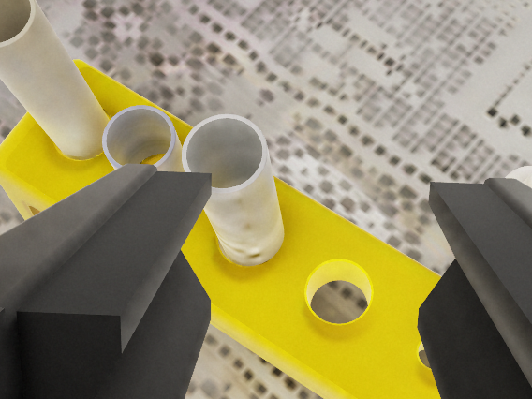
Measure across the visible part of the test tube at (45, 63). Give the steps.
Real span ≈ 1.6 cm
Opposite edges: (12, 92), (65, 47)
Apparent span = √((65 - 12)² + (92 - 47)²) = 70 px
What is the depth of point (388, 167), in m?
0.256
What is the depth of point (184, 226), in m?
0.084
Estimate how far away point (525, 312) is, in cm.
6.0
